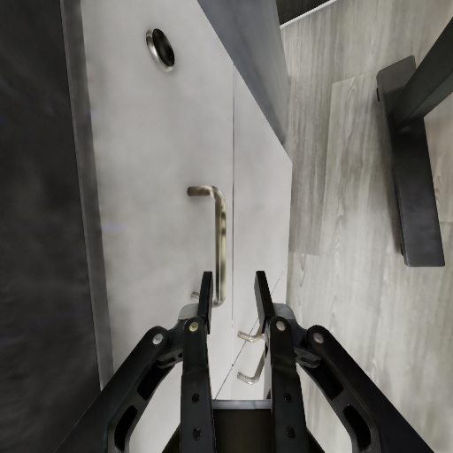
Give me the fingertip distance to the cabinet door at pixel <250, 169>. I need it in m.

0.205 m

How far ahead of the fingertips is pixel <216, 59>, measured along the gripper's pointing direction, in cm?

14.8 cm

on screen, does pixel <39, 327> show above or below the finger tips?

Below

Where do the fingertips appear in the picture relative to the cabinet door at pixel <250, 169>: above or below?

Below

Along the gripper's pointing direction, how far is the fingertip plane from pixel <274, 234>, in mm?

301 mm

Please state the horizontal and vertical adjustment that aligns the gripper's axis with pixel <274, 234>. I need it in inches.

5.2 in to the right, then 6.2 in down

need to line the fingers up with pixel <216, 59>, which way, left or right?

Left

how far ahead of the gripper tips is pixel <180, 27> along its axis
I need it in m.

0.099 m

